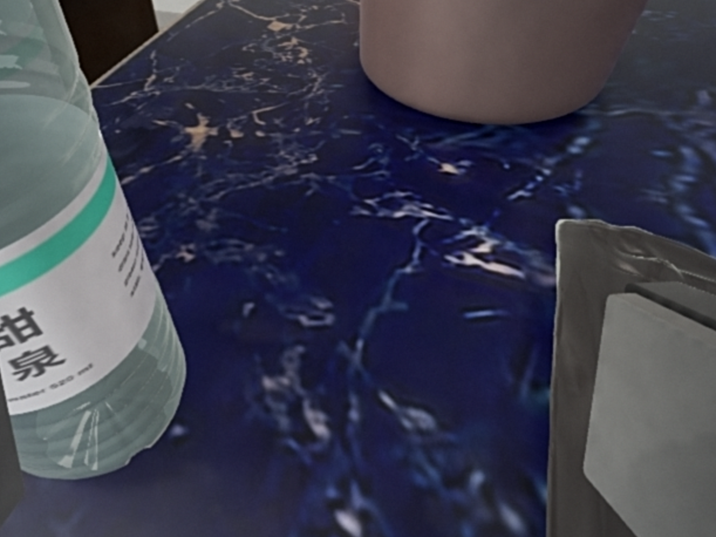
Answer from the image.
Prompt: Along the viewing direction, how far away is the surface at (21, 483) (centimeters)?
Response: 6.2 cm

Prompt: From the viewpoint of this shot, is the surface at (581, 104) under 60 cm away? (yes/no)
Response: Yes

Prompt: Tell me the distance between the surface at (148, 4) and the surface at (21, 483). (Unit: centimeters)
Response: 52.7 cm

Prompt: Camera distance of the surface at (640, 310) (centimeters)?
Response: 6.1 cm

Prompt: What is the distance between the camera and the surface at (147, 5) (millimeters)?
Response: 466 mm

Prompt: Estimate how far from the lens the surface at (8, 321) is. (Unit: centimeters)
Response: 8.9 cm

